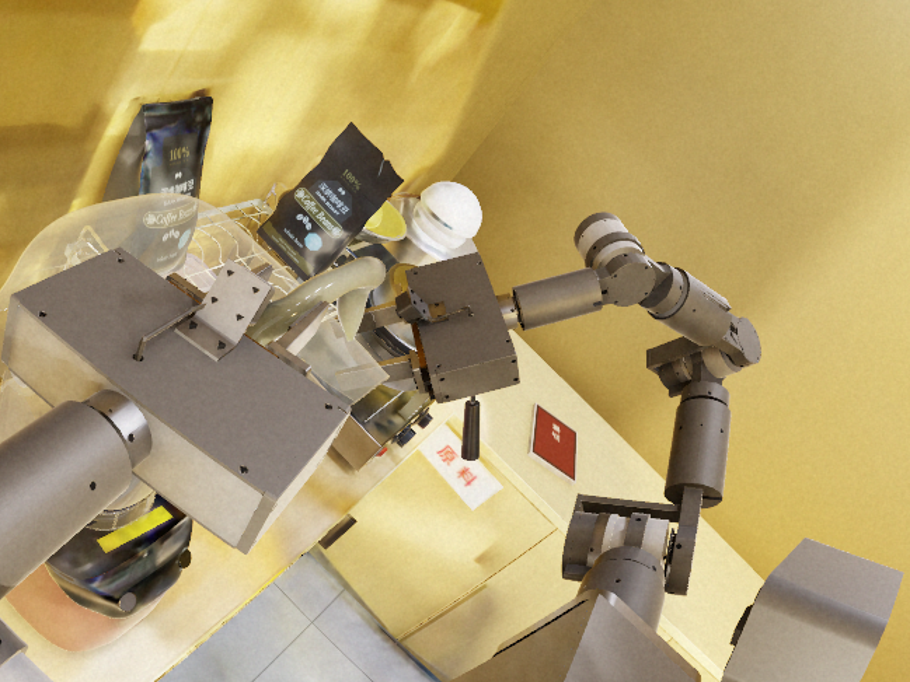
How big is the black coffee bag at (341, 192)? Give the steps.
Physical size ~ 21.7 cm
Opposite edges: (280, 256), (381, 152)
Size in pixels = sqrt((381 - 280)**2 + (256 - 152)**2) = 145 px
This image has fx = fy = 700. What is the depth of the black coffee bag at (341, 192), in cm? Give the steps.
Distance from the camera = focal length * physical size / size in pixels = 700 * 21.7 / 145 = 104.8 cm
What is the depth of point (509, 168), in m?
1.899
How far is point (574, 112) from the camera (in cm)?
178.5
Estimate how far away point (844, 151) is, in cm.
148.2
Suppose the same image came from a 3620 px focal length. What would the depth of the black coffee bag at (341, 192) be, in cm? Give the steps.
Distance from the camera = focal length * physical size / size in pixels = 3620 * 21.7 / 145 = 541.8 cm
